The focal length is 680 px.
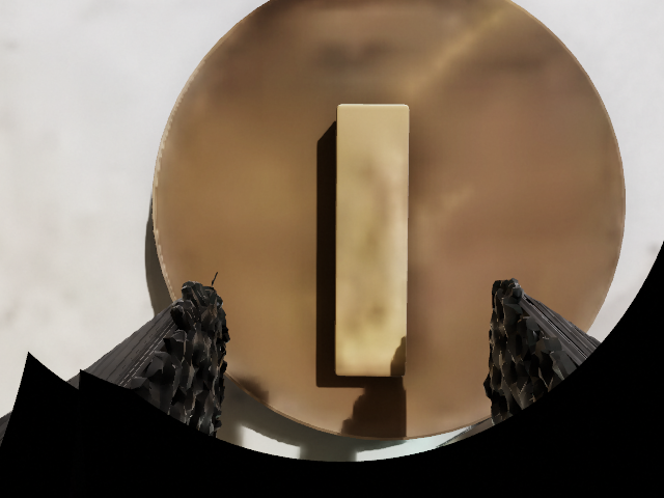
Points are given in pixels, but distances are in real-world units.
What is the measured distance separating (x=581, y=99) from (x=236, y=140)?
0.256 ft

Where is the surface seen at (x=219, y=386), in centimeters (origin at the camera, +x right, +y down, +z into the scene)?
(-1.8, 2.3, 11.1)

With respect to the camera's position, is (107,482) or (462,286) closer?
(107,482)

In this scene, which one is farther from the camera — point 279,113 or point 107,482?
point 279,113

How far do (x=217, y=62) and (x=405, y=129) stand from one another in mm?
47

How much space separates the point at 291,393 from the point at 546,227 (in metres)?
0.07

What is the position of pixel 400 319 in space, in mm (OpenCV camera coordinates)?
(14, 15, 141)

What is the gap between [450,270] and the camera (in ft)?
0.50

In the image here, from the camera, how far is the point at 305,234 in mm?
154

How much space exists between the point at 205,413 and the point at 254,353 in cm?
5.6

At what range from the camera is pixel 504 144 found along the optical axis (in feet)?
0.50

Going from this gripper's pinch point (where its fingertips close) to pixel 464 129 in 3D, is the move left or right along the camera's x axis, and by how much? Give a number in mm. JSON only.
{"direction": "right", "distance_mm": 26}

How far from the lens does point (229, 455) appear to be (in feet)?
0.06

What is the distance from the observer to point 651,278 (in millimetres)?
16

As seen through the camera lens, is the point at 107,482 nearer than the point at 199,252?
Yes

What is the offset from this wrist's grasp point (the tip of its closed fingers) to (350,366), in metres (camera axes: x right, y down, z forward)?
(0.000, 0.013, 0.030)

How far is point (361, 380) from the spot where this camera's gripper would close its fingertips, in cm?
4.8

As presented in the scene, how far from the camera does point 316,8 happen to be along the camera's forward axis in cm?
15.1

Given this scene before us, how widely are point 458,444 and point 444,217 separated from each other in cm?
13.8

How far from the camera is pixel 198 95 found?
15.3cm

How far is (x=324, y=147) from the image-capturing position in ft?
0.50

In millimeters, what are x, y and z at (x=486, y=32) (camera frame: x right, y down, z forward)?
(34, -48, 150)

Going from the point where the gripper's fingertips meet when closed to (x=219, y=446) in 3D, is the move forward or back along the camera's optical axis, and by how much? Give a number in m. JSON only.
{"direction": "back", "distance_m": 0.095}

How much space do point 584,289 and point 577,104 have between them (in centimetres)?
4.2

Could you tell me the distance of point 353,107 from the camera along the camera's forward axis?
13.8cm
